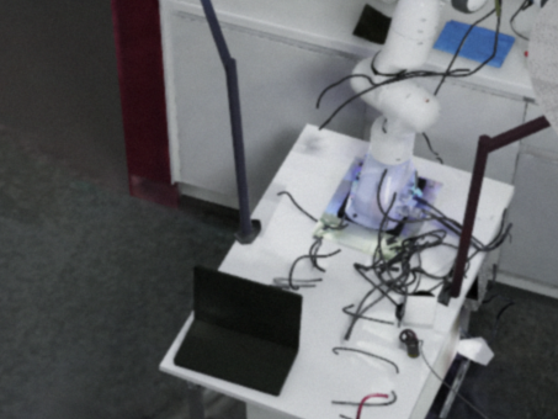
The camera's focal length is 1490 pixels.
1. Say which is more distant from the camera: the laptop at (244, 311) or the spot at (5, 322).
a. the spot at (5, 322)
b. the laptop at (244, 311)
a
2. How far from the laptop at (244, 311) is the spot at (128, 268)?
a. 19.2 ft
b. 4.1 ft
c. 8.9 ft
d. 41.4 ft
b
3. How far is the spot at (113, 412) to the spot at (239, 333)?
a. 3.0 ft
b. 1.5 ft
a
